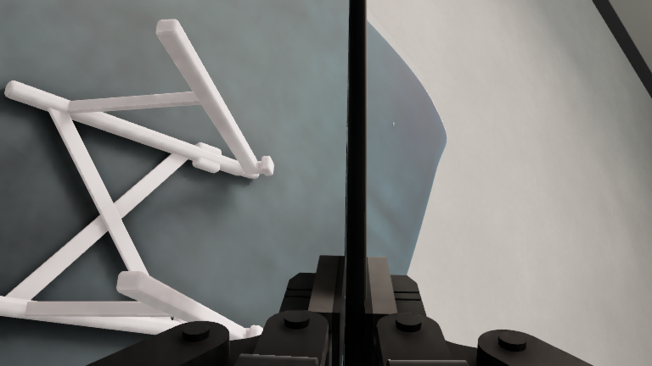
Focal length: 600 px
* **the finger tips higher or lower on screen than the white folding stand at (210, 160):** Lower
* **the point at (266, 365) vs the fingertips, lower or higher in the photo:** Lower
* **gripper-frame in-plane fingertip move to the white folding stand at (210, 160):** Left: 12 cm / down: 3 cm
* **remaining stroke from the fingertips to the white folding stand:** 34 cm
